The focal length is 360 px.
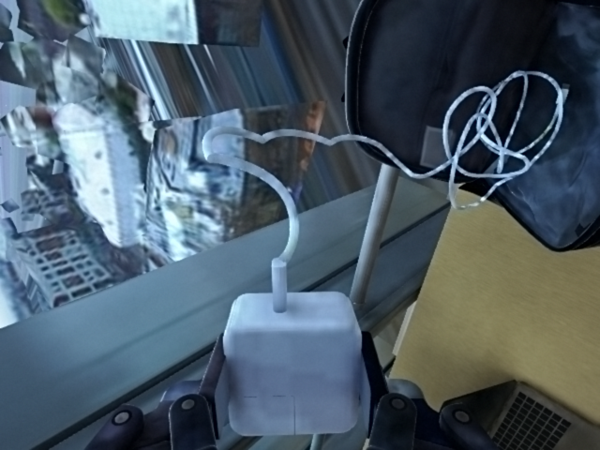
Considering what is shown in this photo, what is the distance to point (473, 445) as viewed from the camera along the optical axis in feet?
0.334

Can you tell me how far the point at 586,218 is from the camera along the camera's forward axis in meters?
0.411

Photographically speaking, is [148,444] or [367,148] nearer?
[148,444]

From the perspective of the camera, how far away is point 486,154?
1.887 ft

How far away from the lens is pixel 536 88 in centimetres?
52.2

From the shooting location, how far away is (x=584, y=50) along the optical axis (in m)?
0.442

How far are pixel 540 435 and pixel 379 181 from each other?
0.692 meters

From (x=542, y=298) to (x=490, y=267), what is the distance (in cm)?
11.2

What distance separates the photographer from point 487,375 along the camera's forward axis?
0.887m

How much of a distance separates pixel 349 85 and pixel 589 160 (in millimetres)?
294

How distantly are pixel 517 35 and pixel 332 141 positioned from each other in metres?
0.400

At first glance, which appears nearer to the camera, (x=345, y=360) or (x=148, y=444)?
(x=148, y=444)

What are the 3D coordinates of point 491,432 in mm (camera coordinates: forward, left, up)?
(910, -482, -522)

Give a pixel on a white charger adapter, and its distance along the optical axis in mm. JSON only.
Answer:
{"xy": [317, 364], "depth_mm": 145}

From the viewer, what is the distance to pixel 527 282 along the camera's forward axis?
76.2cm

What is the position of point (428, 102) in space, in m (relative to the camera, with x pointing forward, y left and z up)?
(0.512, -0.182, 0.173)

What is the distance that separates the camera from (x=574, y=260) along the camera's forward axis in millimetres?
691

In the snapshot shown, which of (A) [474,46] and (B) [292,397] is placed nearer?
(B) [292,397]

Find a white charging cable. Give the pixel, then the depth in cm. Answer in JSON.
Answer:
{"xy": [268, 136], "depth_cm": 19.6}
